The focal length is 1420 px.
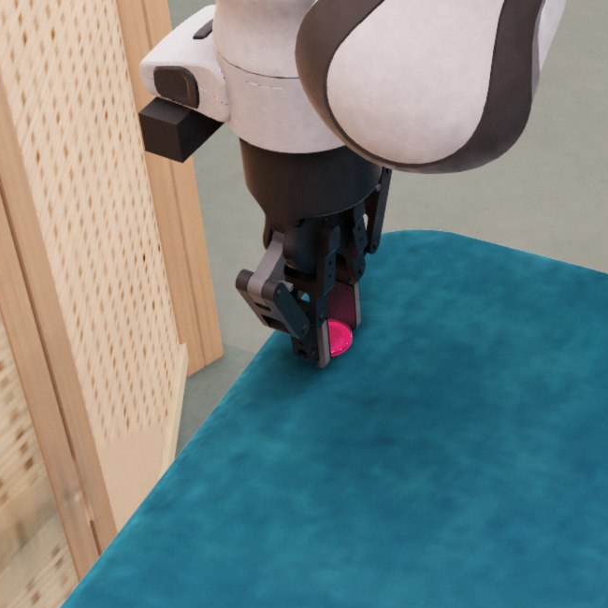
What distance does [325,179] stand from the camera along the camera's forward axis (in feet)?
2.389

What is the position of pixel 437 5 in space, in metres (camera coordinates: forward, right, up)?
(0.535, 0.050, 0.113)

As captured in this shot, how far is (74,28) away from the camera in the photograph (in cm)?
132.8

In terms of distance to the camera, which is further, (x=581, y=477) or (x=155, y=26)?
(x=155, y=26)

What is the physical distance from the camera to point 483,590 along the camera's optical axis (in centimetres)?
71.8

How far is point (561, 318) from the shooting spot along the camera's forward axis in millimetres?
863

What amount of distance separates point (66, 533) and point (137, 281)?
0.357m

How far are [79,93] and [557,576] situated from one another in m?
0.782

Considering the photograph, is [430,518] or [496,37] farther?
[430,518]

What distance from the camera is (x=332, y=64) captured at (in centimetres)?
56.4

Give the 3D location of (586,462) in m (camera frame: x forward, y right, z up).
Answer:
(0.776, 0.154, -0.086)

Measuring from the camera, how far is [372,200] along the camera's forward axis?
2.721 ft

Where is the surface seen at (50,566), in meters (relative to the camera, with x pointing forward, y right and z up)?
(1.335, -0.239, -0.247)

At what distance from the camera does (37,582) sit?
1327 millimetres

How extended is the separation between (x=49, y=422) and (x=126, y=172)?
1.294ft

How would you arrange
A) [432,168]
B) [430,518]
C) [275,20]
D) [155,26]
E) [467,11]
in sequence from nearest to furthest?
[467,11], [432,168], [275,20], [430,518], [155,26]

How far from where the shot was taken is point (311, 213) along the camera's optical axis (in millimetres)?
743

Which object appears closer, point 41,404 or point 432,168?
point 432,168

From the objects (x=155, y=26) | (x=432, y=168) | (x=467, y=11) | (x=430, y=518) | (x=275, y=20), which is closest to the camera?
(x=467, y=11)

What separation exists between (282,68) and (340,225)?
0.468 ft

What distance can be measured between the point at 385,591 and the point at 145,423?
3.014 ft

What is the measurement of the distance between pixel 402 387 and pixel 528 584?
15.4cm

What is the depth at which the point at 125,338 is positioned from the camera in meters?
1.518
